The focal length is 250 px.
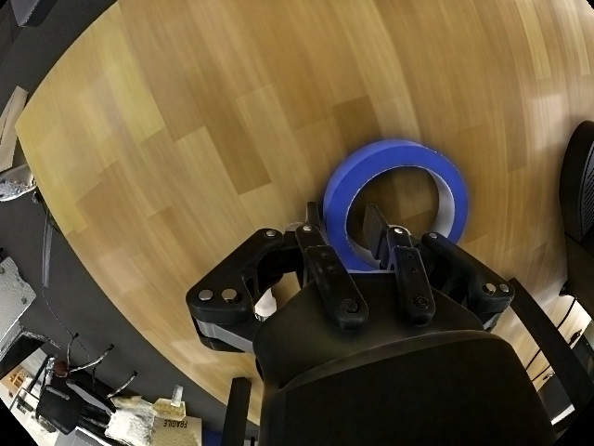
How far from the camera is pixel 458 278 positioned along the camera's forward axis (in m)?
0.106

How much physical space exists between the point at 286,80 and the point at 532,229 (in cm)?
26.8

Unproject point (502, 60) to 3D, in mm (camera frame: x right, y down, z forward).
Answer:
(153, -121, 115)

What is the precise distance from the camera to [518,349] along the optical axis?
0.294 m

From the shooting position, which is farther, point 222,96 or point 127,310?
point 127,310

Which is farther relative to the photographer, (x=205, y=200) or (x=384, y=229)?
(x=205, y=200)

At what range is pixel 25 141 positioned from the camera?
0.139 metres

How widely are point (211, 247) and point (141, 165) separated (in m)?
0.083

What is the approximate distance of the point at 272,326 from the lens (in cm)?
7.3

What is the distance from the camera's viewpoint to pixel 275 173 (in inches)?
6.37

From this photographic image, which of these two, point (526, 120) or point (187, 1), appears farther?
point (526, 120)

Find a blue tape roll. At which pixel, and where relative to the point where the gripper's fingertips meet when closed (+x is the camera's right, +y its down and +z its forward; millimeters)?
(397, 149), offset (27, -36, -41)

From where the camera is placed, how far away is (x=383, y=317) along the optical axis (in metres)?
0.076

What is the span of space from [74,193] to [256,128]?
7.19 inches

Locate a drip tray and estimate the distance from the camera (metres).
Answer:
(571, 160), 0.131 metres

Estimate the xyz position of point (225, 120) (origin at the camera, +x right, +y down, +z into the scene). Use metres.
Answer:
(-0.045, -0.065, 0.145)

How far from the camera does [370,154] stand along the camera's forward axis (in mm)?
133

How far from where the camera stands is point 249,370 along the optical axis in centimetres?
27.3

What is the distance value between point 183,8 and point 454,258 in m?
0.214
